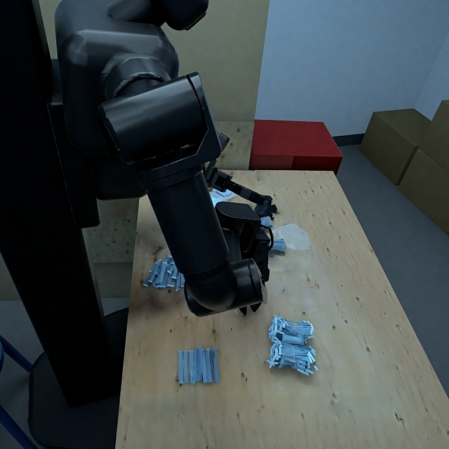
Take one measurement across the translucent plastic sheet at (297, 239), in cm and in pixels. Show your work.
True size ~ 12.4 cm
Edges: (280, 226), (309, 248)
Apparent size = sqrt((309 - 280)**2 + (248 - 226)**2) = 36 px
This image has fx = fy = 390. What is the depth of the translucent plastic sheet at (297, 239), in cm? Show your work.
Depth = focal length * true size / apparent size = 390 * 12.4 / 36 = 134.3 cm
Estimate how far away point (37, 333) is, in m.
0.993
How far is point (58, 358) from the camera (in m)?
1.089
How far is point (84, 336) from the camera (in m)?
1.059
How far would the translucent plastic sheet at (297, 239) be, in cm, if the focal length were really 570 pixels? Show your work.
Depth = focal length * true size / apparent size = 570 * 12.4 / 36 = 196.3 cm
